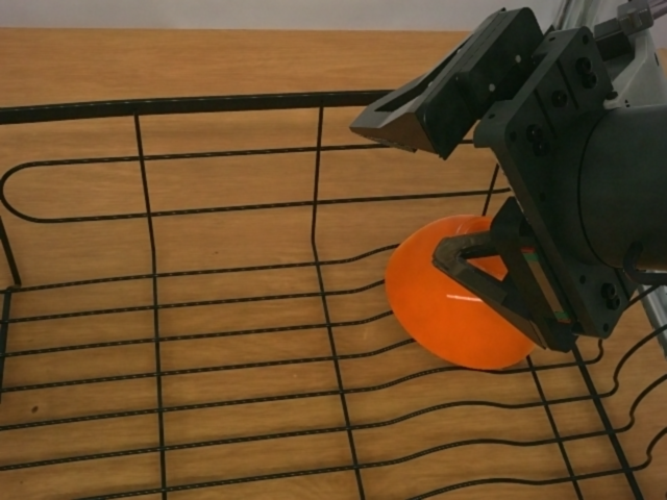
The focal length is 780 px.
[request] Please give distance of pixel (99, 50) from the black wire dish rack @ (100, 108). Answer in cm.
[reply] 30.7 centimeters.
[request] If you measured from the camera, would pixel (436, 327) or pixel (546, 294) be closer?
[reply] Pixel (546, 294).
[request] Can you tell how far the black wire dish rack @ (100, 108) is from the camera, in cm?
[reply] 47.1 centimeters.
[request] Checking: how far is pixel (55, 19) from my camera right now, in cm?
[reply] 76.8 centimeters.
[request] Which one is farther, camera-wise: pixel (49, 490) or pixel (99, 50)?
[reply] Pixel (99, 50).
[request] Checking: how far is pixel (370, 172) from my camera right now, in cm?
[reply] 67.6 centimeters.
[request] Estimate the distance between the camera and pixel (452, 496). Answer in cm.
[reply] 49.7 centimeters.
